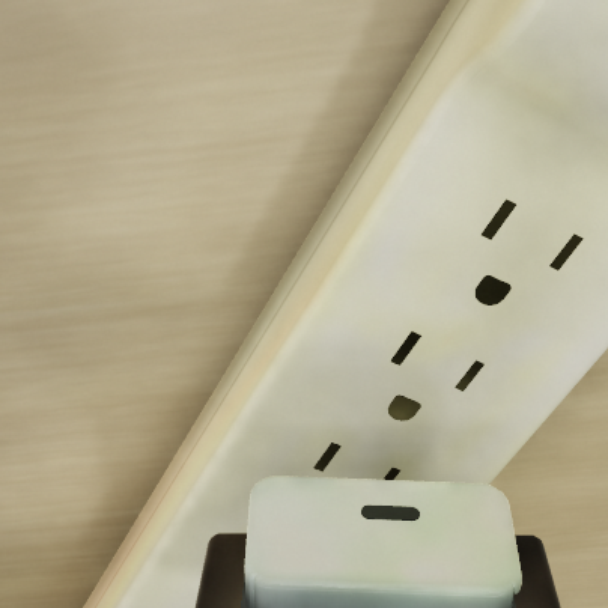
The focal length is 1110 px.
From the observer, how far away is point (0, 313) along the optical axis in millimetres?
218

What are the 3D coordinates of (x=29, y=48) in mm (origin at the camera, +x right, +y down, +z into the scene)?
(-45, -42, 186)

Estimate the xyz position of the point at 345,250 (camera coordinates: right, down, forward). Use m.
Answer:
(0.007, -0.008, 0.177)

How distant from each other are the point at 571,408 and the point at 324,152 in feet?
0.255

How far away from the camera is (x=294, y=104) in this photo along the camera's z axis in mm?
190

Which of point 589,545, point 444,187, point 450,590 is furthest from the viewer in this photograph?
point 589,545

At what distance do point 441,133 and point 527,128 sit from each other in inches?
0.49

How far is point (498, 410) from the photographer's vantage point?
194 mm

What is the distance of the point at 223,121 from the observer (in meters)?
0.192

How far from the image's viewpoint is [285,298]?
0.200 m

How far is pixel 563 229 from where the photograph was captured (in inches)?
6.77

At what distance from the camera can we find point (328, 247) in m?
0.185

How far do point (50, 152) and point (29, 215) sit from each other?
1.4 centimetres

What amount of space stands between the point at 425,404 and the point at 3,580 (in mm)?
127

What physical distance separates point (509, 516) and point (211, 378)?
0.281ft

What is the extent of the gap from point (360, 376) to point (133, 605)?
78 mm

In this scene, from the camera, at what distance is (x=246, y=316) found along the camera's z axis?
0.710 feet

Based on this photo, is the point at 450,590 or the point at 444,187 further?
the point at 444,187

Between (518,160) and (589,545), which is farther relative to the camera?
(589,545)

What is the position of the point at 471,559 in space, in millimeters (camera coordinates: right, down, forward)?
(23, 35, 150)

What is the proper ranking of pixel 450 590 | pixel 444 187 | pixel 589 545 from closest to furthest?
pixel 450 590 < pixel 444 187 < pixel 589 545

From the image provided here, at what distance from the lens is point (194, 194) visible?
201 mm
